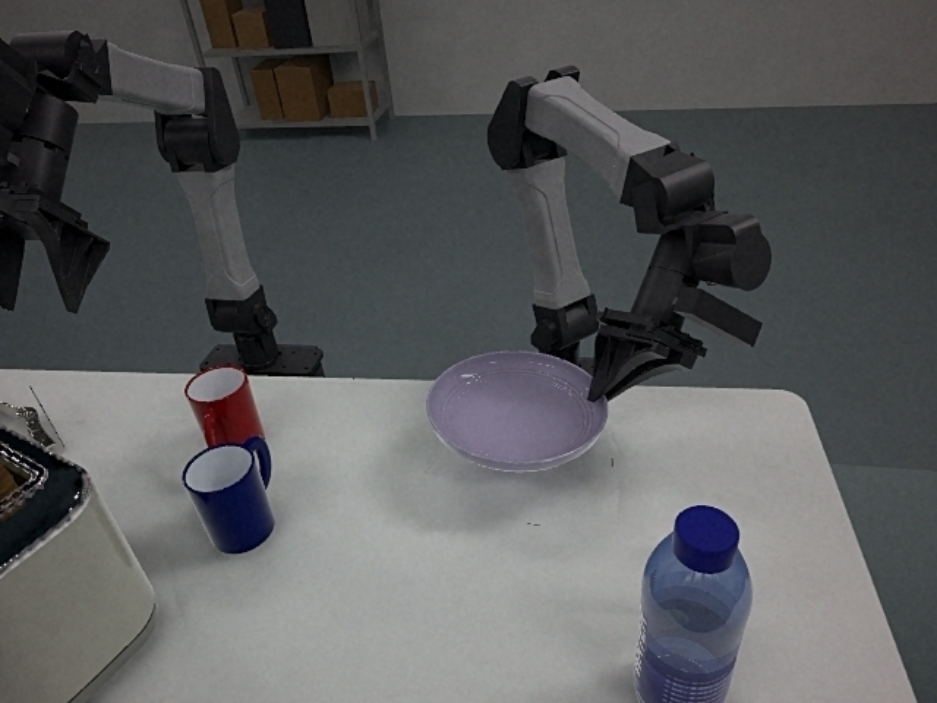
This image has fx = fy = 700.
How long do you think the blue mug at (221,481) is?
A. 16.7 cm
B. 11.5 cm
B
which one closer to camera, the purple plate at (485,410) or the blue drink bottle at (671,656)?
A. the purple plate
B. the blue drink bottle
B
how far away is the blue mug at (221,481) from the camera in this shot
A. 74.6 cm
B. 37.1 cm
A
